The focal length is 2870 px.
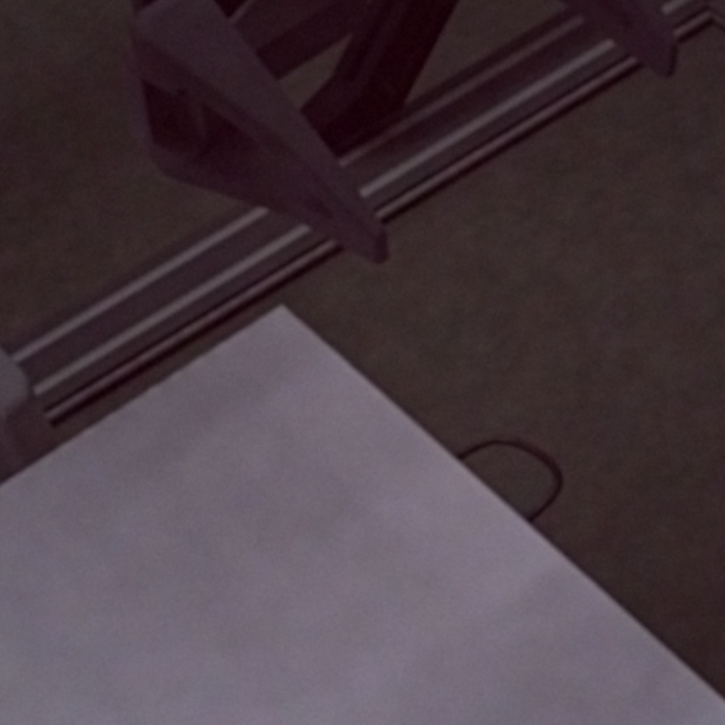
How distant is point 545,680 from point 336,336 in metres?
1.095

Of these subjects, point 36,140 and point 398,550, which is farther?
point 36,140

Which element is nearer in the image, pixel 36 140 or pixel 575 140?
pixel 575 140

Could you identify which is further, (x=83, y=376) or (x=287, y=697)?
(x=83, y=376)

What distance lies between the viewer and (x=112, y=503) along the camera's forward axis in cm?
91.8

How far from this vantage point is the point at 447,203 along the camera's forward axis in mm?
1977

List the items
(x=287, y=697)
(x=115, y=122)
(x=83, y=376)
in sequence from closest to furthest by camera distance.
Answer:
(x=287, y=697), (x=83, y=376), (x=115, y=122)

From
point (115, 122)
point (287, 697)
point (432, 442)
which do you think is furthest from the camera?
point (115, 122)

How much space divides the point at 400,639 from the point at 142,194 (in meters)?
1.252

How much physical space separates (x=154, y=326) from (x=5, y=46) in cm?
41.3

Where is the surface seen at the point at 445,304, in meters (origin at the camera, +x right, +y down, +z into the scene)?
(0.055, -0.039, 1.903)

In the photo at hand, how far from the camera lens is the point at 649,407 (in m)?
1.786

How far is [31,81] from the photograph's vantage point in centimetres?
220.5

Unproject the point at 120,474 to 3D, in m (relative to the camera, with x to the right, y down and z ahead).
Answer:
(-0.078, 0.036, 0.926)

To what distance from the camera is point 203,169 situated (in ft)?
2.385

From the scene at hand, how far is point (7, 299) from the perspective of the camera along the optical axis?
202.2 cm

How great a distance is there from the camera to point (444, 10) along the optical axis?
6.392 ft

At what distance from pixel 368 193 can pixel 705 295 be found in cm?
26.3

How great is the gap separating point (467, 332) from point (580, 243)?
0.104 meters

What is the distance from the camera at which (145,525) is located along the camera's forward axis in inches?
35.69

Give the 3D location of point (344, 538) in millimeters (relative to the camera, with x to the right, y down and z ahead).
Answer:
(-5, 54, 880)

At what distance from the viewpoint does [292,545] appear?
884 mm

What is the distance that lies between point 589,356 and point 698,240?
12.1cm
